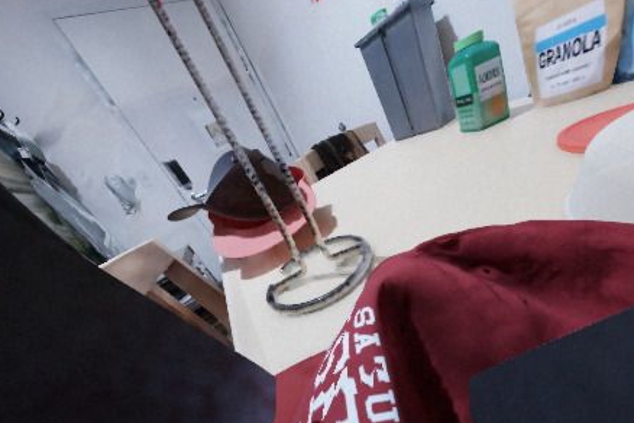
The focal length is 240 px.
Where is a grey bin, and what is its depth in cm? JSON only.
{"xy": [391, 47], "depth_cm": 73.1}
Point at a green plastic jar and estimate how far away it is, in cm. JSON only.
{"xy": [478, 68], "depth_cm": 49.6}
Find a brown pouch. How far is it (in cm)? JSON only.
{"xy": [589, 12], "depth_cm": 40.1}
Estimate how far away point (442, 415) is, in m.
0.082
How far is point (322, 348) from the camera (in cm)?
18.2
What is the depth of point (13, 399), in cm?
1.8
